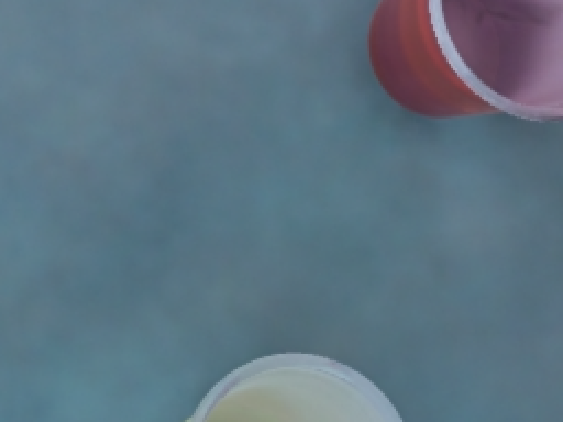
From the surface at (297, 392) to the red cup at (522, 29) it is 6.4 inches.
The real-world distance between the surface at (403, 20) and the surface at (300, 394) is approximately 5.0 inches.
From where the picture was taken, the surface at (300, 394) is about 40.6 inches away.
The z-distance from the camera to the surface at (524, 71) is 43.9 inches.
